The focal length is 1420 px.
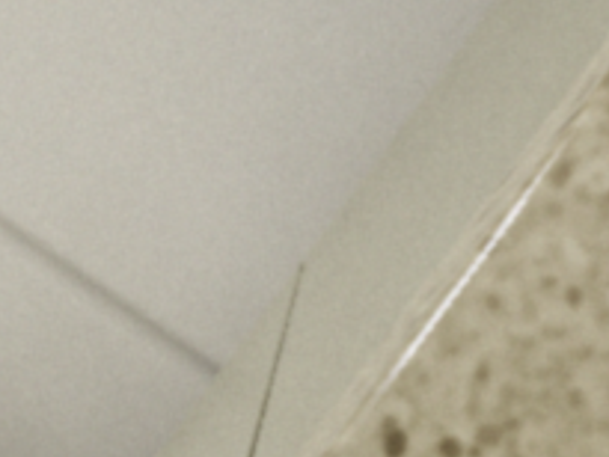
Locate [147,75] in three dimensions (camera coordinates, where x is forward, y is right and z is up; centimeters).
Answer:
(119.2, -12.6, 12.3)

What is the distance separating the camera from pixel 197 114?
119.5 cm

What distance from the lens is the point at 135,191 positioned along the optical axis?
1209 mm

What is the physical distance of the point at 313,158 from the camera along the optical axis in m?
1.196

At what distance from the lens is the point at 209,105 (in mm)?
1193

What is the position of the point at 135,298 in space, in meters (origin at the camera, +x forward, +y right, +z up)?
(1.225, -0.142, -0.060)

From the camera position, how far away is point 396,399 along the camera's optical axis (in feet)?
1.212

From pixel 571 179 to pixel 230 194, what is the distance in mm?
858

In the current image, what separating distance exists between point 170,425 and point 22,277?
0.177m

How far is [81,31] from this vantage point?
1.189m

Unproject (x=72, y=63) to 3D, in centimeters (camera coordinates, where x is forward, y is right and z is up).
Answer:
(119.4, -18.5, 13.2)

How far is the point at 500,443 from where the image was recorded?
1.214 feet

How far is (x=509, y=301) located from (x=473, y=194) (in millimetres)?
206

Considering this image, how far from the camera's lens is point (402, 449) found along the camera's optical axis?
37.2cm

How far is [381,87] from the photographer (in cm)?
118.3
